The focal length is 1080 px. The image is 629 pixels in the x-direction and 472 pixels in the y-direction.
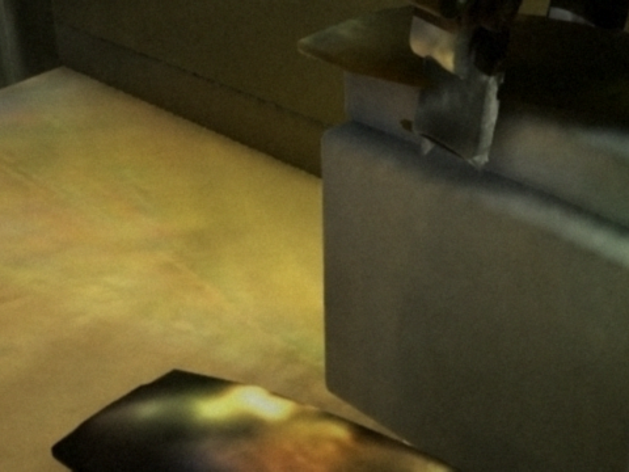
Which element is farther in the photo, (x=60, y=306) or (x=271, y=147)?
(x=271, y=147)

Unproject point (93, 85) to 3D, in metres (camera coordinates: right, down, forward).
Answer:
(-0.181, -0.123, 0.880)

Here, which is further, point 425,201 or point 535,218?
point 425,201

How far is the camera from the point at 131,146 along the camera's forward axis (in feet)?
2.49

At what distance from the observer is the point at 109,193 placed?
686mm

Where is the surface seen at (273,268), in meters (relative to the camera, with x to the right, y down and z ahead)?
(-0.023, 0.018, 0.591)

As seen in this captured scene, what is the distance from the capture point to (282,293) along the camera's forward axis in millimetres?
566

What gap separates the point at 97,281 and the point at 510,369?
330 millimetres

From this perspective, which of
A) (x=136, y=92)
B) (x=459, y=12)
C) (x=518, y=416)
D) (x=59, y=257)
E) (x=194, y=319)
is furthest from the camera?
(x=136, y=92)

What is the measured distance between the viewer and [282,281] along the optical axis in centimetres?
57.8

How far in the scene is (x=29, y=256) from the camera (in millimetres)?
611

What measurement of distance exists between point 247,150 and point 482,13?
0.49 m

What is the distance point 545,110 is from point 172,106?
0.56 m

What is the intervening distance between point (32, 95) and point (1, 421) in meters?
0.45

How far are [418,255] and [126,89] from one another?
58.1cm

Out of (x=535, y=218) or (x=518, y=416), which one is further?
(x=518, y=416)

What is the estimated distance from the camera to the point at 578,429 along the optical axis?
288 millimetres

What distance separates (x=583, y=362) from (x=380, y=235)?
76mm

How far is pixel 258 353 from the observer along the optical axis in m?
0.52

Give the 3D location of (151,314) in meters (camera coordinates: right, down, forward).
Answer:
(-0.084, 0.040, 0.550)

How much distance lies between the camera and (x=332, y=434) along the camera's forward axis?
0.24 m

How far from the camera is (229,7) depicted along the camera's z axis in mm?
713

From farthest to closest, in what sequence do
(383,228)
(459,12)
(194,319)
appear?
(194,319) → (383,228) → (459,12)
